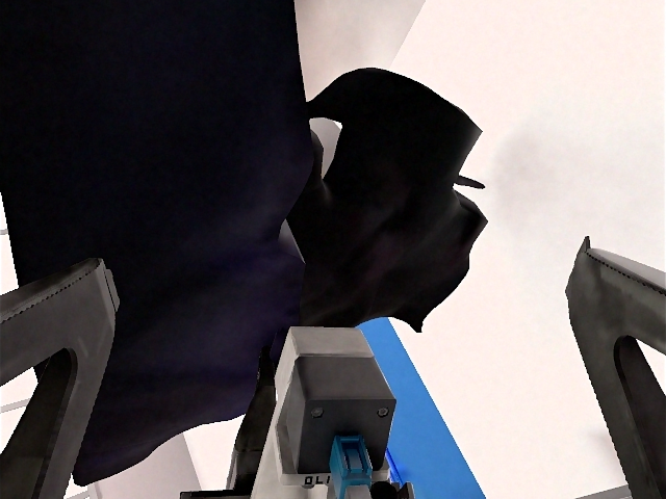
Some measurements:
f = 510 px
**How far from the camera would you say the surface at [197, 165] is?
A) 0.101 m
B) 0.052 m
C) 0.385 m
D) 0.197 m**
D

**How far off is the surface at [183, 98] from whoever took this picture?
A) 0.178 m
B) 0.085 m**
A

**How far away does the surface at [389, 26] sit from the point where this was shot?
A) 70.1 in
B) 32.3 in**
B

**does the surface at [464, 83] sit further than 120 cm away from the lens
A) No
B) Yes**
A

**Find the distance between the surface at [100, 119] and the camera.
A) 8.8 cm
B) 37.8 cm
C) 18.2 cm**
C

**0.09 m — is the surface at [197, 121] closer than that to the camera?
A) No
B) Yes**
A

